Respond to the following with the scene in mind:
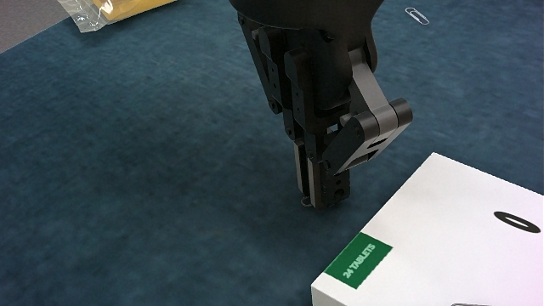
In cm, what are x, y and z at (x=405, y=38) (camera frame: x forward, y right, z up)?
(52.0, 9.6, 8.3)

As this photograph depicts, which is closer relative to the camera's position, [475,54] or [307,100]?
[307,100]

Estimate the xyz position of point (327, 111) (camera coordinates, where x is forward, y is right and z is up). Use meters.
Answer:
(0.347, 0.027, 0.020)

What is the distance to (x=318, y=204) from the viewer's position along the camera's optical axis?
39.1 centimetres

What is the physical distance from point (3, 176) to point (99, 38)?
6.29 inches

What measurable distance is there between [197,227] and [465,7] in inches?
11.16

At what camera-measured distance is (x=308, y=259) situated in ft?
1.21

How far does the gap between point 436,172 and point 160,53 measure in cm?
24.8

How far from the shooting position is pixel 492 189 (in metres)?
0.36

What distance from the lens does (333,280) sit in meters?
0.33

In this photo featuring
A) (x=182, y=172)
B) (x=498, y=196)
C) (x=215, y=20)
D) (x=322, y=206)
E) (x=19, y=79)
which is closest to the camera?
(x=498, y=196)

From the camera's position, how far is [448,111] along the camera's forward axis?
451 mm

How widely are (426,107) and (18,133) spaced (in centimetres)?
26.7

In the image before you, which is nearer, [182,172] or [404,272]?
[404,272]

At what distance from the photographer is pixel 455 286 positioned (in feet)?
1.05

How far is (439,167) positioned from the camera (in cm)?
38.0

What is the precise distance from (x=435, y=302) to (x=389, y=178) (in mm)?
108

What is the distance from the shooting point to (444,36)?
51.7 centimetres

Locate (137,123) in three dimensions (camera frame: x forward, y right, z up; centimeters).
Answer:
(47.3, -8.8, 1.9)

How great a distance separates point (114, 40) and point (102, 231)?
207mm

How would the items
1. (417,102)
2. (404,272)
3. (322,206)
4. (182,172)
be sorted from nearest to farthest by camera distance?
(404,272) < (322,206) < (182,172) < (417,102)

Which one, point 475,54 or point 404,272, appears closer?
point 404,272

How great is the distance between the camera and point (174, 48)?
0.54 m
